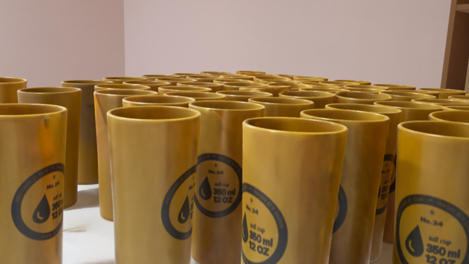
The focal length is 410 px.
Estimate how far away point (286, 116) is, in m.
0.387
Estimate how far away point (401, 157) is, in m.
0.260
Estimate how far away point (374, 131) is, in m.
0.288
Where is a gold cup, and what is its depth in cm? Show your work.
Location: (163, 146)
Endpoints: (111, 184), (194, 184)
Size in pixels = 194 - 111 = 83 px
Physical size ≈ 5.8 cm
Depth = focal length · physical size / size in pixels = 410 · 5.8 / 83 = 28.7 cm
